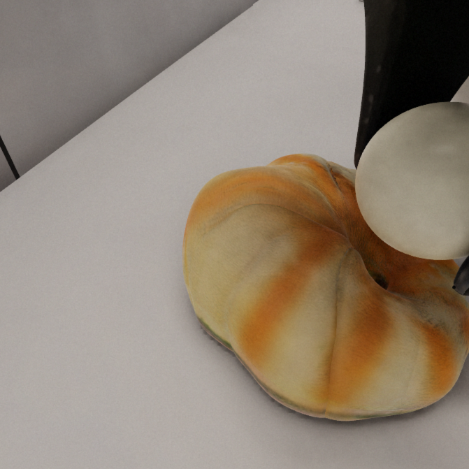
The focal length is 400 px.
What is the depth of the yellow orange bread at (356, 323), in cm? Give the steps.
Real size ≈ 9.7 cm
Edges: (206, 183), (438, 400)
Size in pixels = √((438 - 206)² + (400 - 183)²) = 318 px
Depth = focal length · real size / size in pixels = 400 · 9.7 / 318 = 12.2 cm
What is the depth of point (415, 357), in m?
0.112
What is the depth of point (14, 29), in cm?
20.3
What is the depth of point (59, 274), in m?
0.168
